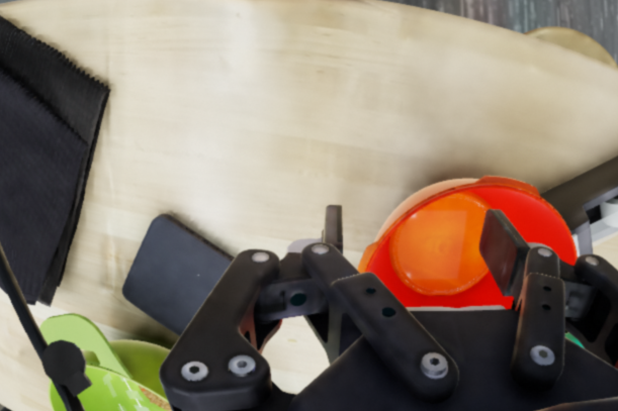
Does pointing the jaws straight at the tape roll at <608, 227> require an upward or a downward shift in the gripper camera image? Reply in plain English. Shift down, then it points at the tape roll at <608, 227>.
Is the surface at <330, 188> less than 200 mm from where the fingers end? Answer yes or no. Yes
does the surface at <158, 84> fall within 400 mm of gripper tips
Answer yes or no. Yes
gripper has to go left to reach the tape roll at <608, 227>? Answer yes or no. No
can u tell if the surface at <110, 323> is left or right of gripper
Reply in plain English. Pretty sure it's left.
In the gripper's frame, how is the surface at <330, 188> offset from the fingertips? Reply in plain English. The TCP reaches the surface at <330, 188> after a tool-frame translation of 41 mm left, 25 mm down and 101 mm forward.
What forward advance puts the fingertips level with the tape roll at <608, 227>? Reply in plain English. Estimated 40 mm.
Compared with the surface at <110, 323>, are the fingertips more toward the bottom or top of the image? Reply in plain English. The fingertips are nearer the top of the image than the surface at <110, 323>.
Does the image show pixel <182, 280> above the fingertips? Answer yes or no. No.
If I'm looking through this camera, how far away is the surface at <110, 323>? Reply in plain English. I'd say 333 mm.
